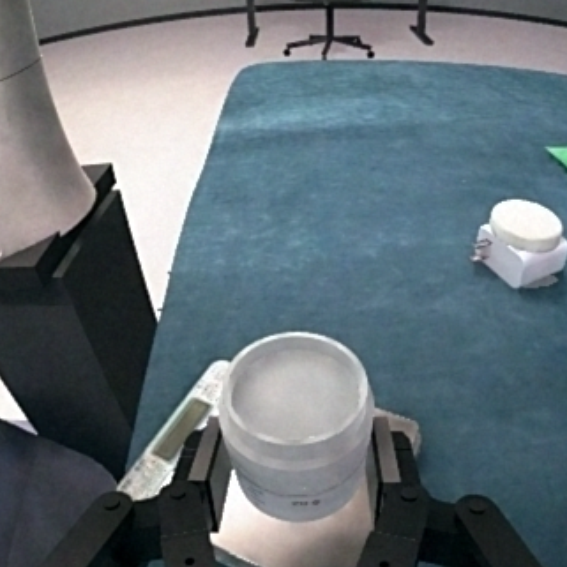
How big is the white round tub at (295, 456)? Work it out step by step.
Real size ≈ 6.3 cm
Edges: (277, 334), (323, 517)
Apparent size = √((323 - 277)² + (517 - 334)²) = 189 px
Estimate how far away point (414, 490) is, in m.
0.137
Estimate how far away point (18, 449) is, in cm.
43.0
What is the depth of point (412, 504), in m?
0.134
